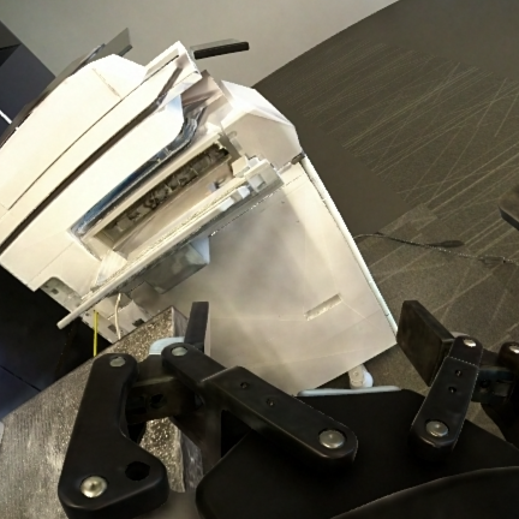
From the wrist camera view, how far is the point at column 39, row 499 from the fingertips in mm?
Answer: Around 447 mm.
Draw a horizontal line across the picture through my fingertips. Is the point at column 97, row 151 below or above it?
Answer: Above.
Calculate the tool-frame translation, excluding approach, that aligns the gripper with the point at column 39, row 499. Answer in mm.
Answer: 272 mm left; 337 mm down.
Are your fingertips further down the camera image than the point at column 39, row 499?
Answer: No.
